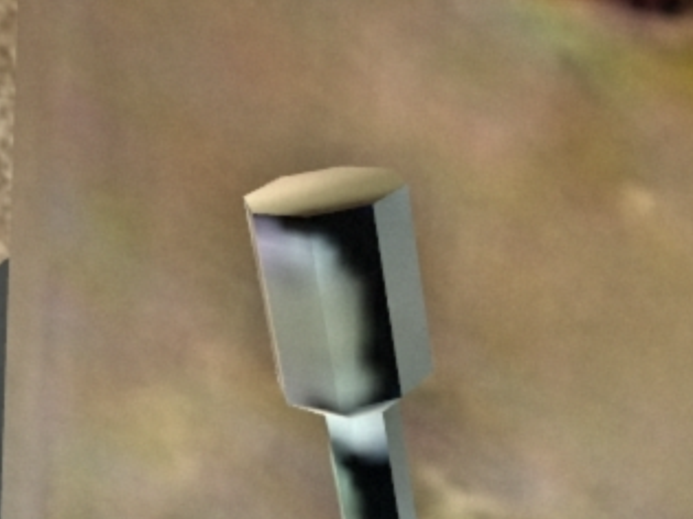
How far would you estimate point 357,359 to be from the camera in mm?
85

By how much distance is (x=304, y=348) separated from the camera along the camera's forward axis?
0.085m

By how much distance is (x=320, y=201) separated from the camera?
8.4 cm

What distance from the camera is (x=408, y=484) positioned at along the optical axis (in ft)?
0.301

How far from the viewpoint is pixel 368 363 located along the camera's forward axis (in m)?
0.085

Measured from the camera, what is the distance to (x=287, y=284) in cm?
8.4

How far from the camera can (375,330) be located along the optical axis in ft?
0.276
